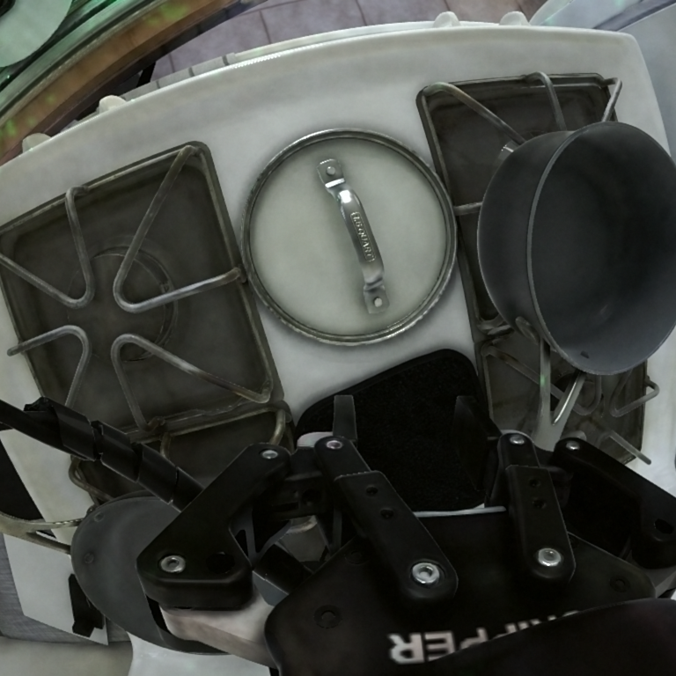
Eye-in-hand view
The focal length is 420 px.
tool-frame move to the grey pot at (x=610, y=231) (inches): right 8.4; up 3.5; forward 6.1
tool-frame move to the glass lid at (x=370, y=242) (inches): left 0.1; up 2.6; forward 4.9
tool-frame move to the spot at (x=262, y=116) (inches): left 3.2; up 6.5; forward 6.7
